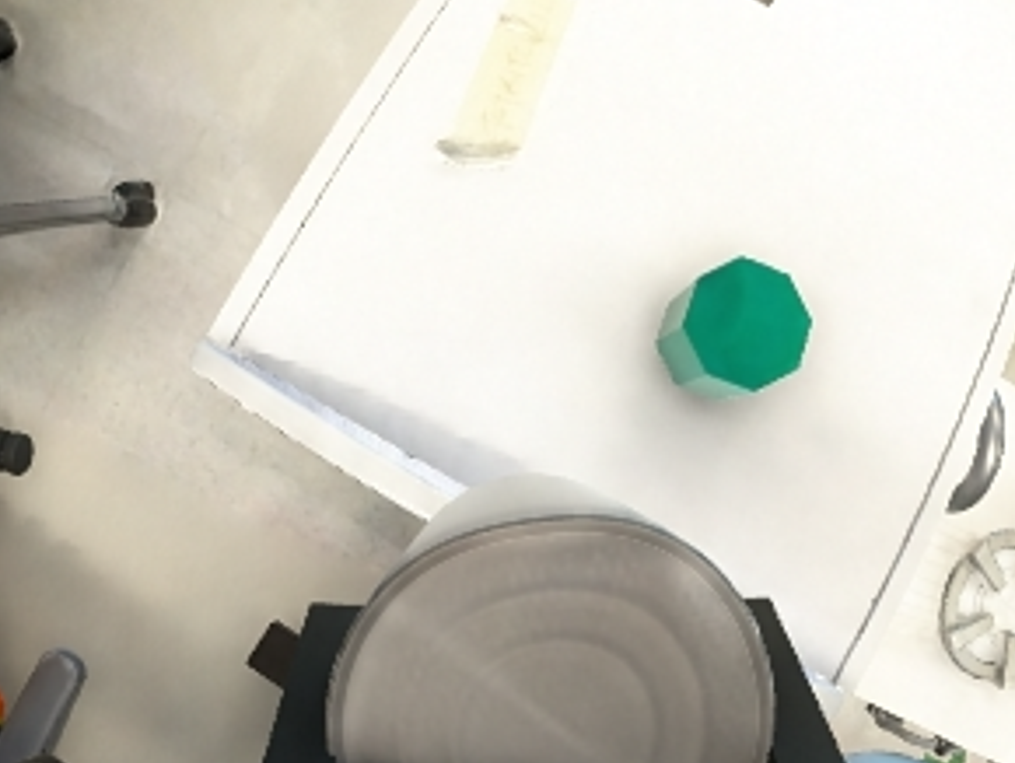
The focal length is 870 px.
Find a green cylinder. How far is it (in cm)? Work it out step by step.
Pixel: (729, 334)
Opposite edges: (704, 273), (761, 388)
Size in pixels = √((761 − 704)² + (388 − 273)²) = 128 px
True size ≈ 3.8 cm
Depth = focal length × true size / size in pixels = 870 × 3.8 / 128 = 25.8 cm
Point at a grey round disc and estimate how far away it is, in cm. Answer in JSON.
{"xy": [498, 729], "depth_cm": 7.6}
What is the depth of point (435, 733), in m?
0.08
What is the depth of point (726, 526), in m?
0.28
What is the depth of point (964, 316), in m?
0.29
